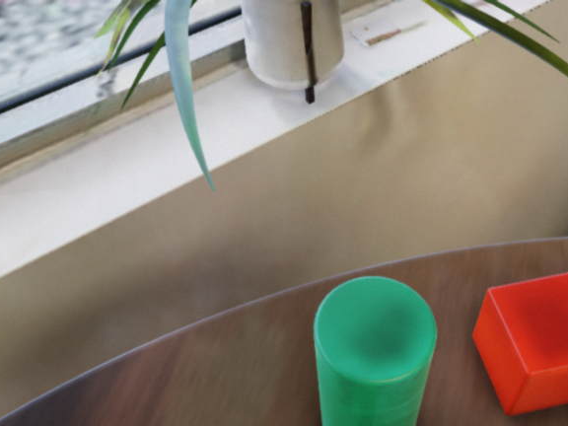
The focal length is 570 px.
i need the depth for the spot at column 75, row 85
58.9 cm.
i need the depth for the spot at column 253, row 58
55.8 cm.
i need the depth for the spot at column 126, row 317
61.8 cm.
